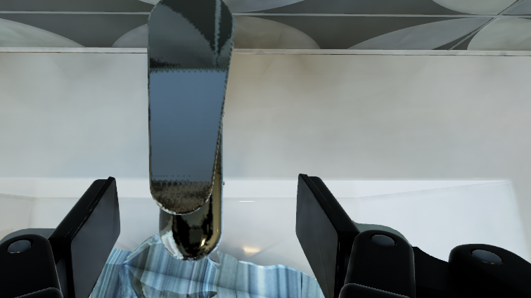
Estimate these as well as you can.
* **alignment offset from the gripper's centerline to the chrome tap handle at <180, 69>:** left 0.01 m / up 0.04 m
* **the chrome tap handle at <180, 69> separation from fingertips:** 0.07 m
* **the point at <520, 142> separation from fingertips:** 0.34 m
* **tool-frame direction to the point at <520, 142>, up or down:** down
